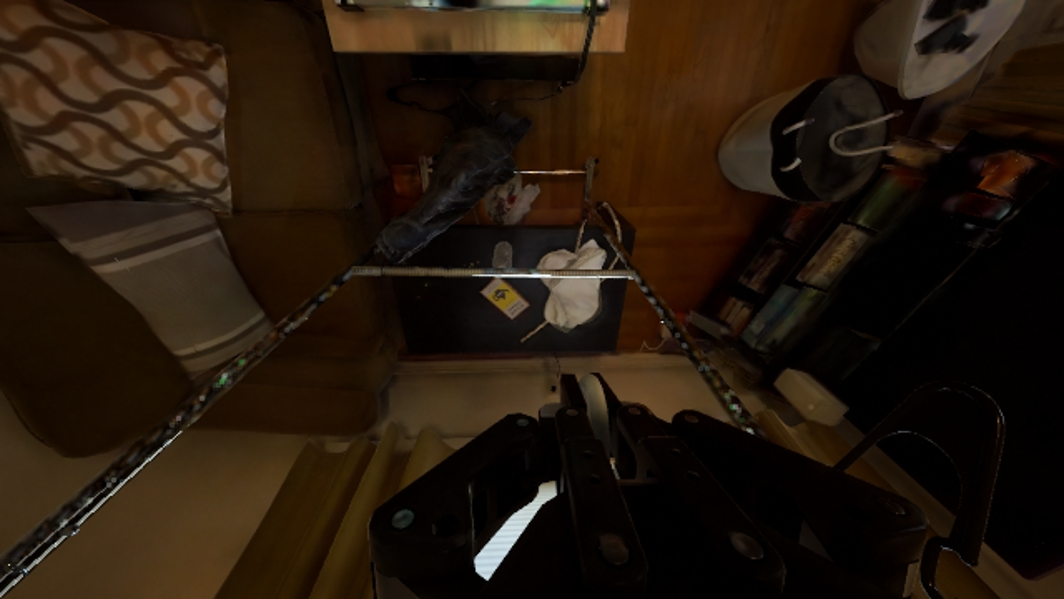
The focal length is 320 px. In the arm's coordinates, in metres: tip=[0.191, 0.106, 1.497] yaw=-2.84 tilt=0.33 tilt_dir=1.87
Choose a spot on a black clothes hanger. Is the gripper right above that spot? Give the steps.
Black clothes hanger: at (965, 431)
Where the gripper would land: (528, 151)
Error right in the image ~ 0.257 m
Error up in the image ~ -0.050 m
Image right, in the arm's axes = (cos(yaw), sin(yaw)) = (cos(-2.84), sin(-2.84)) = (-0.955, -0.297)
Image up, in the arm's axes = (-sin(yaw), cos(yaw)) = (0.297, -0.955)
Move = error right * image right + error up * image up = 0.257 * (-0.955, -0.297) + (-0.050) * (0.297, -0.955) = (-0.260, -0.029) m
Goal = tip + move = (0.191, 0.106) + (-0.260, -0.029) = (-0.069, 0.077) m
Length of the move = sqrt((-0.260)**2 + (-0.029)**2) = 0.262 m
Lined up (within 0.02 m)? 0.262 >= 0.02, so no
